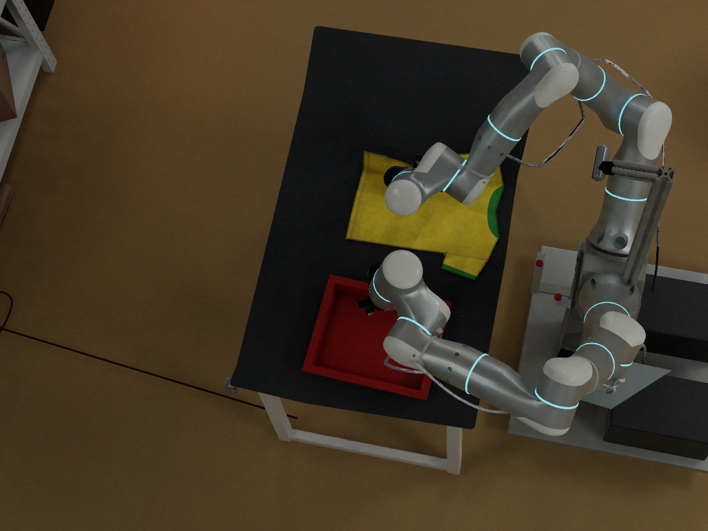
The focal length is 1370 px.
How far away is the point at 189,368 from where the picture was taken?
4.611 meters

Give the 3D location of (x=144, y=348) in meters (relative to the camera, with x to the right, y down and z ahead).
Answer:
(-0.710, 0.280, 4.649)

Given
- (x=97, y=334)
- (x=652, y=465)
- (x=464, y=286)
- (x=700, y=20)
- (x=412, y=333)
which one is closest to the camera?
(x=412, y=333)

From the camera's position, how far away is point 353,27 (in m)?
5.066

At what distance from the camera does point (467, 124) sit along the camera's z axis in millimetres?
4048

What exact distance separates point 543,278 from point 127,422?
1459 millimetres

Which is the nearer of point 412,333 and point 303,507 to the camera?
point 412,333

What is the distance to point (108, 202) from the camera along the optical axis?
15.957 ft

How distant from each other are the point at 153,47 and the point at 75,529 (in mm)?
1799

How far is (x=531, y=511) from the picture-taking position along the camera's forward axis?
4356mm

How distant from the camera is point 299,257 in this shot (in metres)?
3.925

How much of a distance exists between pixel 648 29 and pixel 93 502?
257.4 centimetres

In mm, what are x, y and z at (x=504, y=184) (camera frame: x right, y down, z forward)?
(436, -235, 3968)

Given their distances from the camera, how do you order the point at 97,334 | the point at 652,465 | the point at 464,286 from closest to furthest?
1. the point at 464,286
2. the point at 652,465
3. the point at 97,334

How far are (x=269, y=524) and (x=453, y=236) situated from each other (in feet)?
3.857

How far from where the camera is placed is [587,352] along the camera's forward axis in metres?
3.186

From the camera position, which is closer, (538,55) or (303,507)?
(538,55)

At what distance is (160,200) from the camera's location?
485.2cm

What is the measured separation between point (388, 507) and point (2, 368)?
1399mm

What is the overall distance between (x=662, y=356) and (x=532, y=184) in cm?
78.3

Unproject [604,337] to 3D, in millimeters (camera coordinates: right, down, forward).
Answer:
(603, 174, 3293)

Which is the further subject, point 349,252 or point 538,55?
point 349,252

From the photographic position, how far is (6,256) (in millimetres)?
4810
